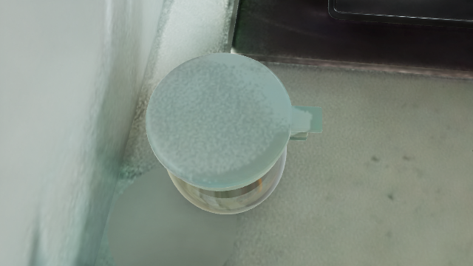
**Question:** Would a 0.04 m slot accommodate the seasoning jar widthwise? Answer in JSON.
**Answer:** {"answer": false}

**Question:** At what distance from the camera does the seasoning jar appear? Answer in m. Round it. Answer in JSON.
**Answer:** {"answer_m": 0.23}

